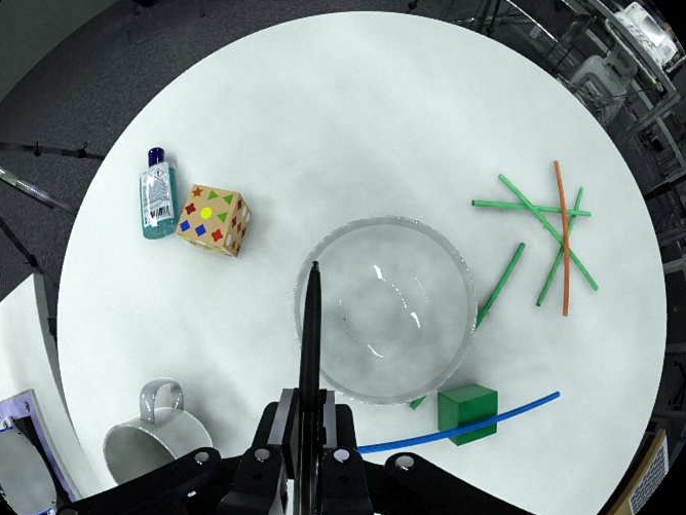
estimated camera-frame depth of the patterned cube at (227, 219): 24.1 cm
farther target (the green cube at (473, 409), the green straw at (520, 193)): the green straw
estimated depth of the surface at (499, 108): 37.8 cm
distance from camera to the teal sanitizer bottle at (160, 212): 25.7 cm
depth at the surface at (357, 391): 20.6 cm
